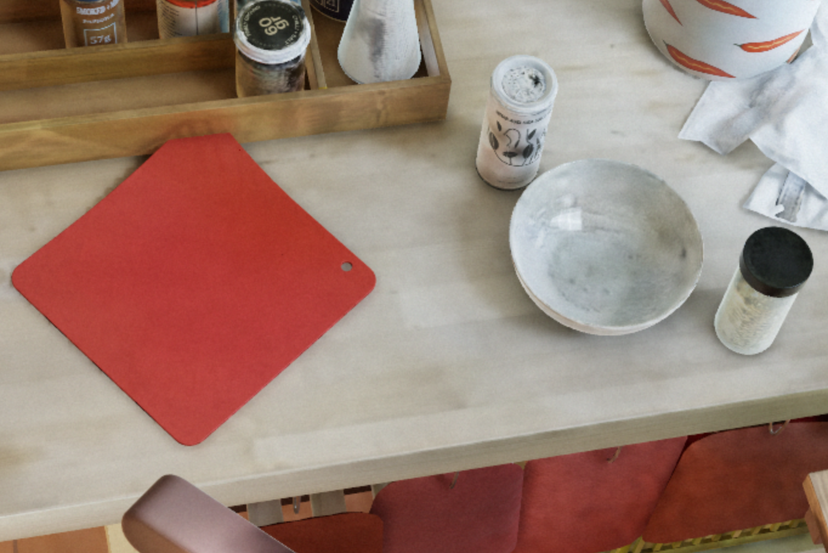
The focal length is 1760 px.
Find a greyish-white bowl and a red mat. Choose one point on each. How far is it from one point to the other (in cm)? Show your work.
Greyish-white bowl: at (640, 263), depth ≈ 131.3 cm
Red mat: at (192, 351), depth ≈ 122.6 cm
Gap in the image plane ≈ 32.1 cm
Depth gap = 131.3 − 122.6 = 8.7 cm
Straight-line distance = √(gap in the image plane² + depth gap²) = √(32.1² + 8.7²) = 33.3 cm
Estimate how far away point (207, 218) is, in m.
1.284
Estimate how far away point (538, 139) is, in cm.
129.2
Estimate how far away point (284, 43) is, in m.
1.267
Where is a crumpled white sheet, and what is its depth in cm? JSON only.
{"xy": [790, 116], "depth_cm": 135.8}
